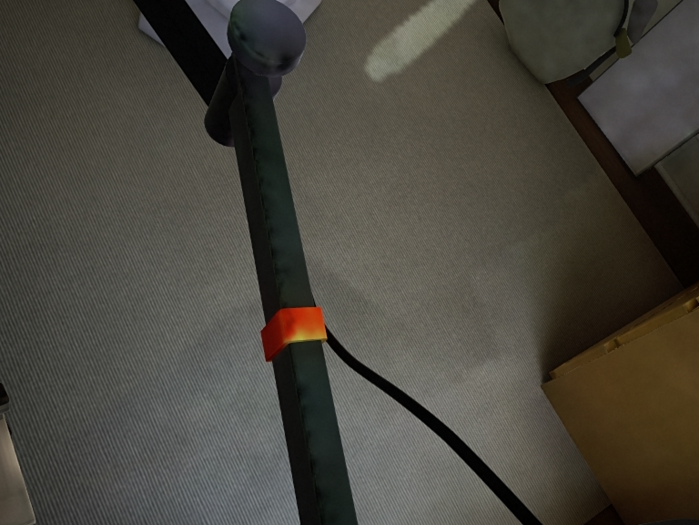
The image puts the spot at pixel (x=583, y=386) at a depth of 1.66 metres.
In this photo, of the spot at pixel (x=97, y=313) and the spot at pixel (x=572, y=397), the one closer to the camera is the spot at pixel (x=97, y=313).
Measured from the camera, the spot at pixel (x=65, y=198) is 1.52 metres away.
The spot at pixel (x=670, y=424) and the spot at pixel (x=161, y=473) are 1.04 metres apart.
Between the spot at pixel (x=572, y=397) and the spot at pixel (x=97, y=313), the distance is 1.09 metres.
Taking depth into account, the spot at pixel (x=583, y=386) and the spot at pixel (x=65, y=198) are 1.23 metres apart.
